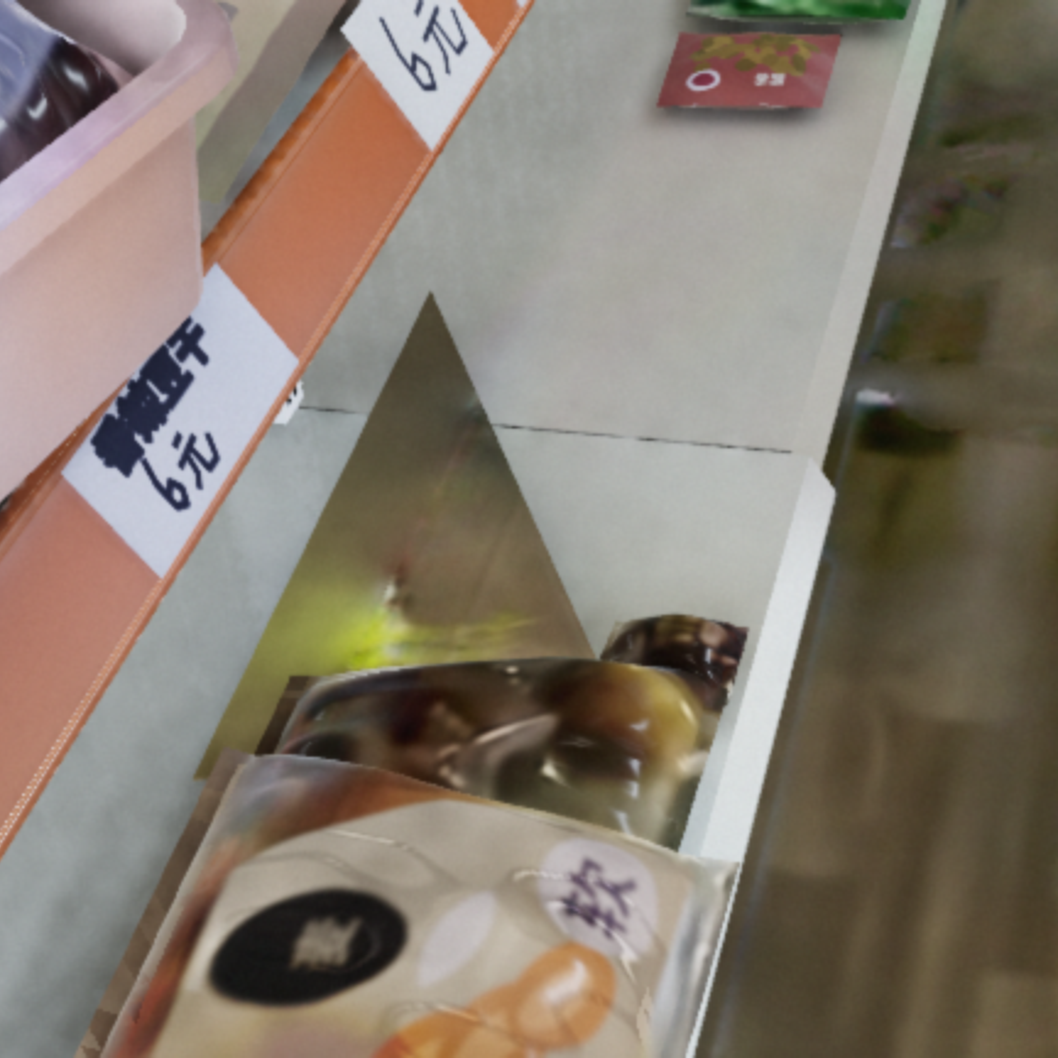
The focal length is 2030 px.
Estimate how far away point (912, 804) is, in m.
1.199
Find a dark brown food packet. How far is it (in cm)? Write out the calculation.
Pixel: (674, 640)
Opposite edges: (612, 627), (739, 659)
Size in pixels = sqrt((739 - 612)^2 + (659 - 627)^2) = 131 px
Actual size: about 7.4 cm
Distance = focal length * actual size / size in pixels = 2030 * 7.4 / 131 = 114.7 cm
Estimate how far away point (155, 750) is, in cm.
108.9
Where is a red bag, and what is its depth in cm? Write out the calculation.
Pixel: (745, 84)
Opposite edges: (669, 69), (832, 69)
Size in pixels = 832 - 669 = 163 px
Actual size: about 13.3 cm
Distance = focal length * actual size / size in pixels = 2030 * 13.3 / 163 = 165.6 cm
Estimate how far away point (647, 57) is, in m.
1.712
